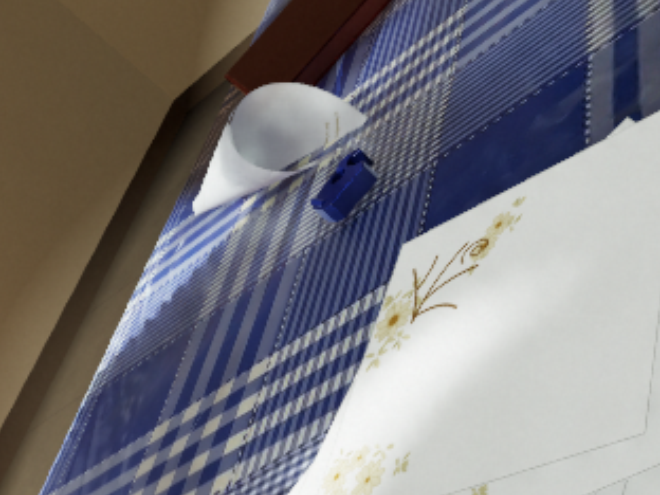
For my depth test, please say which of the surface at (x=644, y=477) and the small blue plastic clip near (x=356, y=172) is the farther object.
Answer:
The small blue plastic clip near (x=356, y=172).
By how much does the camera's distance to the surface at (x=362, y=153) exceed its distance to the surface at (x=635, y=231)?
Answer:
193 mm.
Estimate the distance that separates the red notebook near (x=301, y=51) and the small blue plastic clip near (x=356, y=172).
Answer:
207 mm.
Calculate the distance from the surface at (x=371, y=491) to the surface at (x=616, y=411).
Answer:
84 mm.
